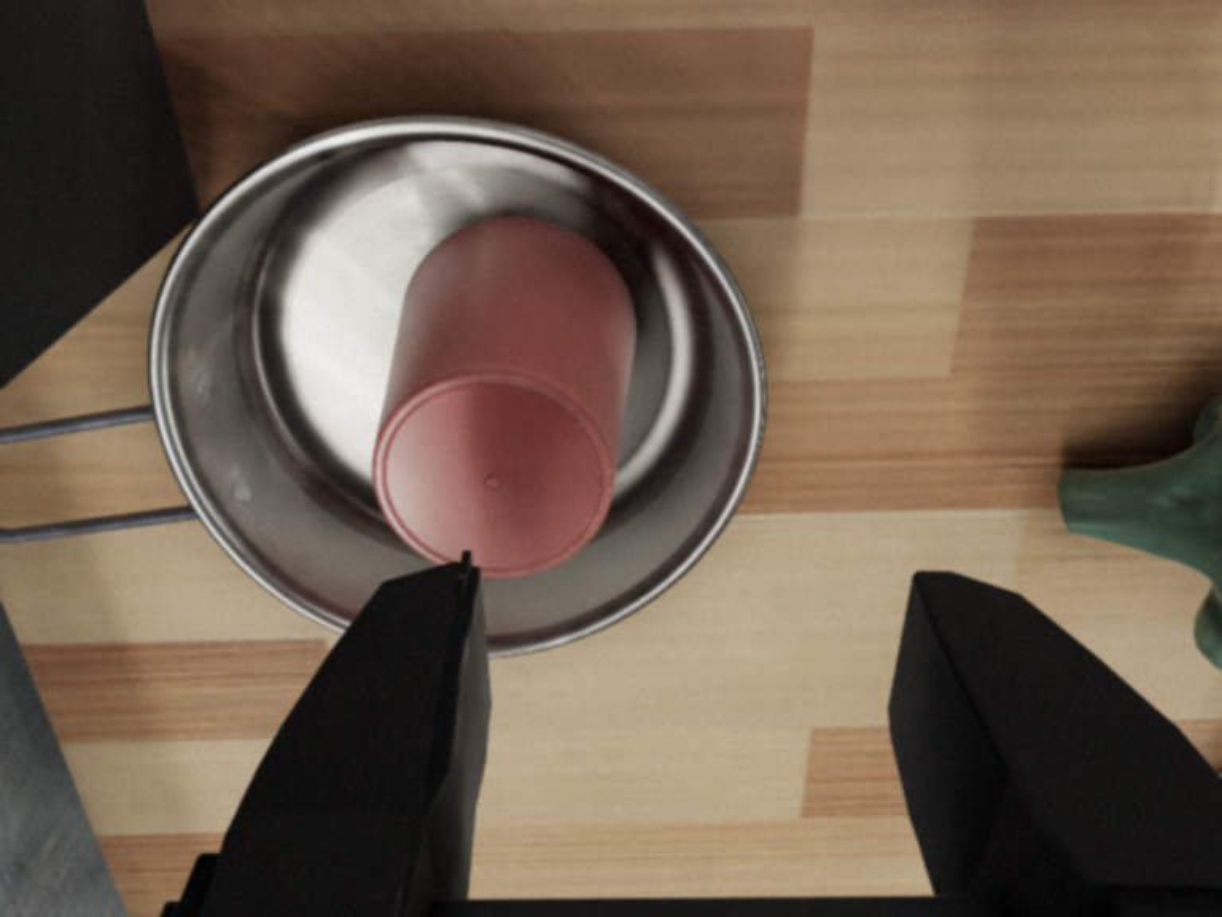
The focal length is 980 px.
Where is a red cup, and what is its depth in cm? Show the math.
Location: (490, 343)
Opposite edges: (389, 374), (623, 420)
Size in pixels = sqrt((623 - 389)**2 + (420 - 374)**2) = 238 px
True size ~ 3.3 cm
Distance = focal length * true size / size in pixels = 980 * 3.3 / 238 = 13.6 cm
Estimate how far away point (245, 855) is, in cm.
7.9
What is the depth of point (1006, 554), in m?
0.207
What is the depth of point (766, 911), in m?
0.084
